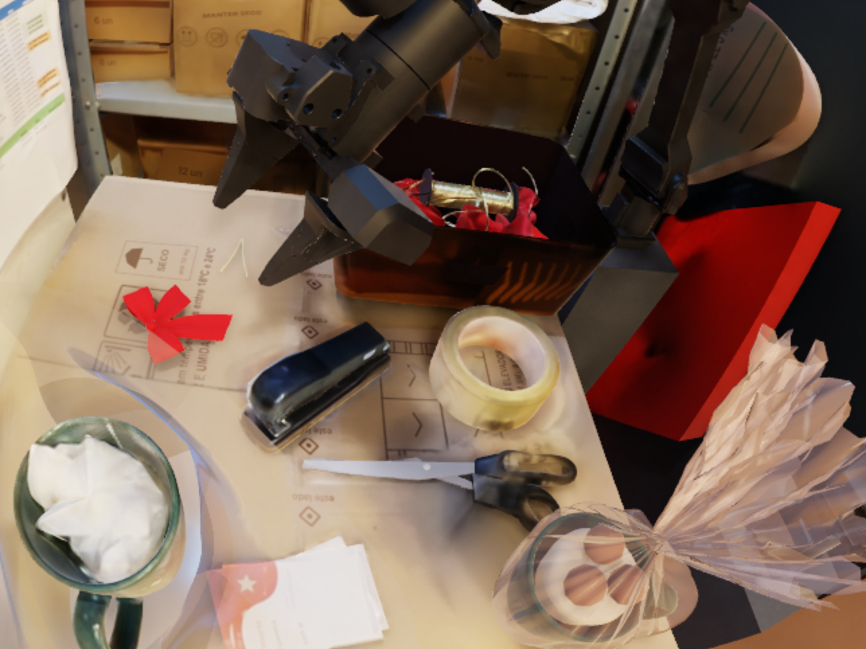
Query: How wide is the clear tape roll located at 530,345, so I know how far to open the claw?
Result: 9.8 cm
